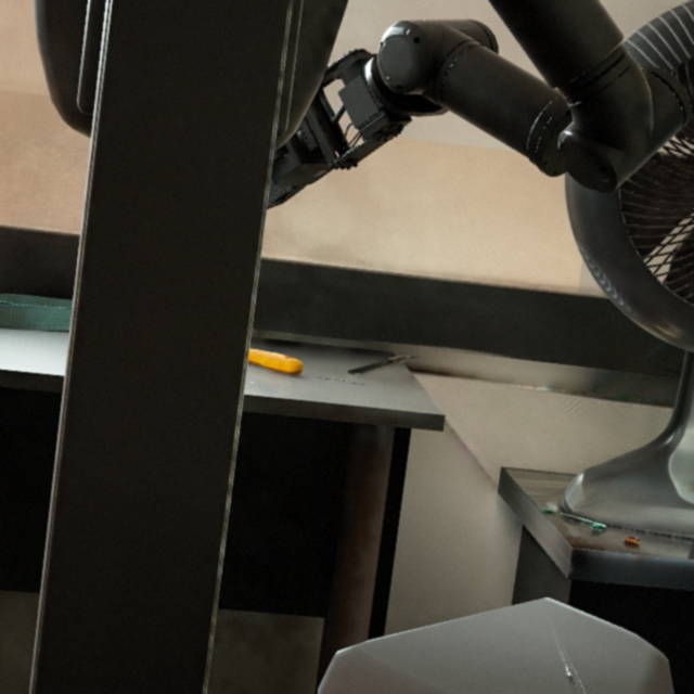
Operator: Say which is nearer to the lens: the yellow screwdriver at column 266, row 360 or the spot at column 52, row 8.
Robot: the spot at column 52, row 8
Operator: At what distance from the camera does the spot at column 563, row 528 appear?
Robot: about 2.36 meters
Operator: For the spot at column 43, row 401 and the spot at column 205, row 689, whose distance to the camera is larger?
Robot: the spot at column 43, row 401
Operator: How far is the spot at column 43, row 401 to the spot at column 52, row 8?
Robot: about 0.74 meters
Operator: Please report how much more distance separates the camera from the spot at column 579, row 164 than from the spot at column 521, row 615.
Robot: about 0.39 meters
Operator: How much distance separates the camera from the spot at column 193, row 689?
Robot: about 1.83 meters
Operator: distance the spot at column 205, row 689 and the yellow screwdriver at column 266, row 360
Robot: about 0.61 meters
